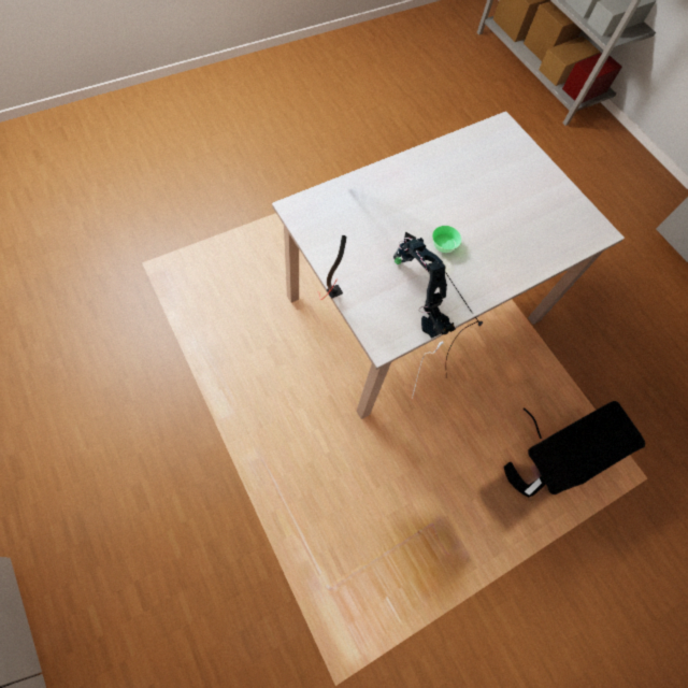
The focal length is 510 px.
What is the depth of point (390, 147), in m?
3.202
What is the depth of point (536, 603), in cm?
215.6
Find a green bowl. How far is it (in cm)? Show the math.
Location: (447, 244)
Endpoints: (433, 239), (461, 239)
Span in the image = 461 - 433 = 28 px
Physical span ≈ 10.6 cm
Distance from the camera = focal length * physical span / span in the image = 510 * 10.6 / 28 = 193.1 cm
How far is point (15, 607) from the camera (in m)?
1.910
